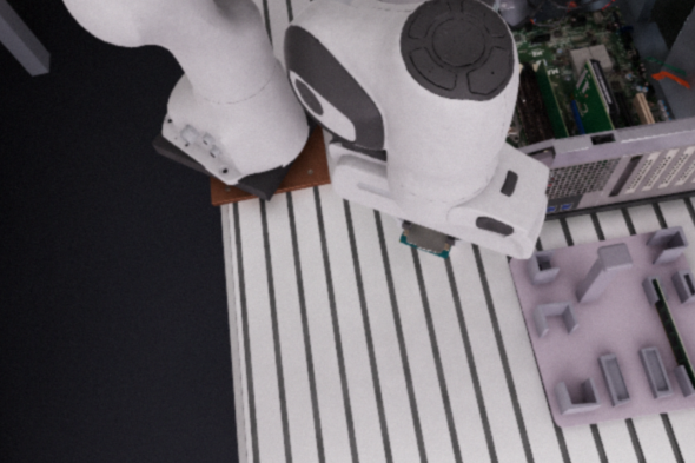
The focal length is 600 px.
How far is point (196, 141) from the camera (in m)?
0.876
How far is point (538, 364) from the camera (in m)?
0.726
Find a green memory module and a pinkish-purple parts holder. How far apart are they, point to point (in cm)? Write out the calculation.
Green memory module: at (676, 350), depth ~ 69.8 cm
Pinkish-purple parts holder: at (594, 303), depth ~ 74.5 cm
Difference in the image plane ~ 9.2 cm
Depth difference = 74.5 - 69.8 = 4.7 cm
Distance = sqrt(difference in the image plane**2 + depth difference**2) = sqrt(9.2**2 + 4.7**2) = 10.3 cm
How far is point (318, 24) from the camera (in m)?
0.407
